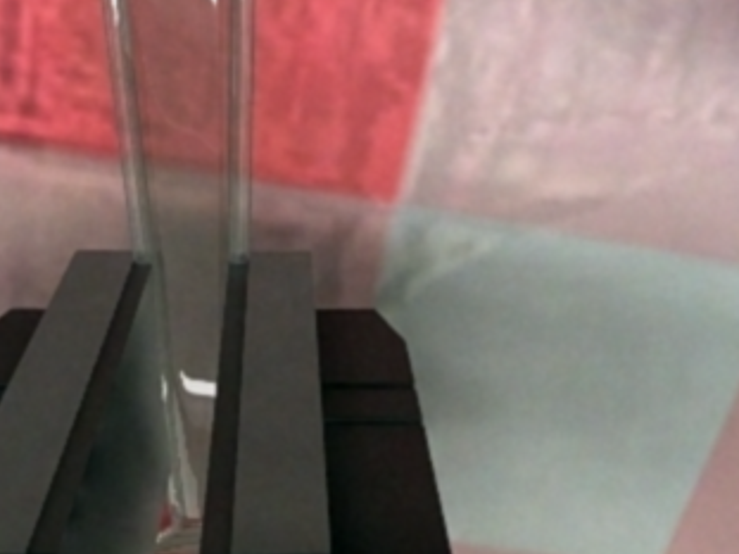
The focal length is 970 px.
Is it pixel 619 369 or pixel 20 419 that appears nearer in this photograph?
pixel 20 419

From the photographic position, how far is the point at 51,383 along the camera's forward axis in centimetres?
6.1

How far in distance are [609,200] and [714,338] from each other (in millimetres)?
20

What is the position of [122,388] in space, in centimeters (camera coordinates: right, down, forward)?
(-1.7, 0.7, 6.4)

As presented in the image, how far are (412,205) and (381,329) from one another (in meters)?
0.02

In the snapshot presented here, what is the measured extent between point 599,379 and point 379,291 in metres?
0.03

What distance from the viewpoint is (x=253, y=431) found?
0.189 ft

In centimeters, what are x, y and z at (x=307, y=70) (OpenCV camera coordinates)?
(-0.6, -1.9, 8.7)

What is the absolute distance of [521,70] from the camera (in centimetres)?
8.8

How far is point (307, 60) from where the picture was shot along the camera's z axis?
0.283ft

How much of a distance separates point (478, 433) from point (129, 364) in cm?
5.1

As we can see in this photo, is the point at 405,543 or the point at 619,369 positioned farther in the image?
the point at 619,369

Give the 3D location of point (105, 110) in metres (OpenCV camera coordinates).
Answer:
(-0.024, -0.015, 0.087)

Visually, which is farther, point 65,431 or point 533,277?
point 533,277

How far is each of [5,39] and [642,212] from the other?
62 mm

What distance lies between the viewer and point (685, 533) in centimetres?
11.6

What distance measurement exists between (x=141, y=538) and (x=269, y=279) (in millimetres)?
22

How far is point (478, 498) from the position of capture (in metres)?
0.11

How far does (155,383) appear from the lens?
0.08 m

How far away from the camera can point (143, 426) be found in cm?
7.3

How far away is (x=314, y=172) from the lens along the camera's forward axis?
9.2cm
